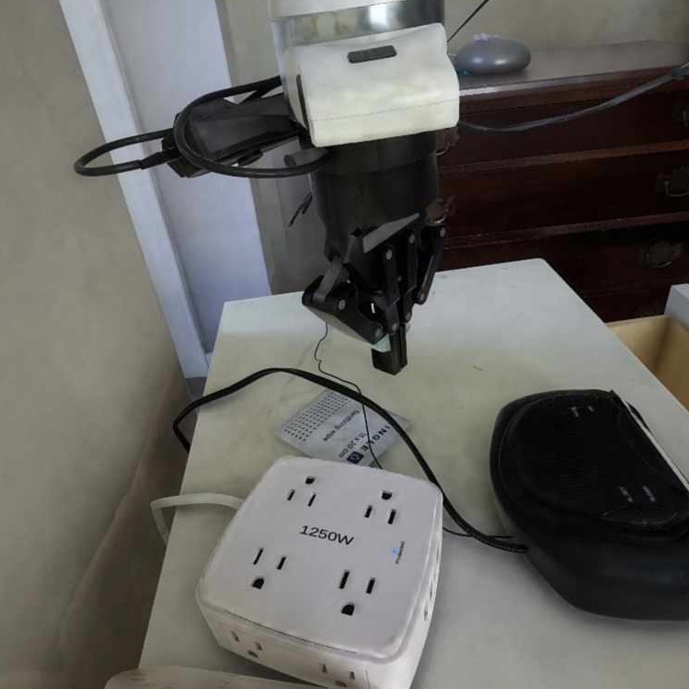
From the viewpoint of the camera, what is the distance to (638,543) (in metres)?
0.23

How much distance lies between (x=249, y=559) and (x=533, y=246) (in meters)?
1.09

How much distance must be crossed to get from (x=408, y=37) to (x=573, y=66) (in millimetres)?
1060

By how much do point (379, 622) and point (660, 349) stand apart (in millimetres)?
525

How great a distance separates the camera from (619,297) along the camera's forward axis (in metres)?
1.26

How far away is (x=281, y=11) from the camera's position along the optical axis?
0.779 feet

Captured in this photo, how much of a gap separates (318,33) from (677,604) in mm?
302

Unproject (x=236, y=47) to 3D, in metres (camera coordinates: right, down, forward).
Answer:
(-0.278, -0.769, 1.325)

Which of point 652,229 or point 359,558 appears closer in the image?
point 359,558

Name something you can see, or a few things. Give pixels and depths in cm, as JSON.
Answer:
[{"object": "black power cord", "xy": [324, 381], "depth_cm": 36.2}, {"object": "grey rounded gadget", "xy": [509, 59], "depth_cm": 104.7}, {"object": "white power strip cube", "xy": [300, 601], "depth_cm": 23.1}]

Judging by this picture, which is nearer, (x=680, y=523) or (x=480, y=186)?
(x=680, y=523)

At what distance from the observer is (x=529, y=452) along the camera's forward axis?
0.924 ft

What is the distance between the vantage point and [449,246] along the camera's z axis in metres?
1.16

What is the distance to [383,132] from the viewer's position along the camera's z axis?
0.21 m

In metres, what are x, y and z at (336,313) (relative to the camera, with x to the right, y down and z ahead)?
(-0.005, -0.018, 0.297)

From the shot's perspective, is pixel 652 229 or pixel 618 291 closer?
pixel 652 229

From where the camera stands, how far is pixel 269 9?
0.25m

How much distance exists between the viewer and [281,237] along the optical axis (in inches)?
63.66
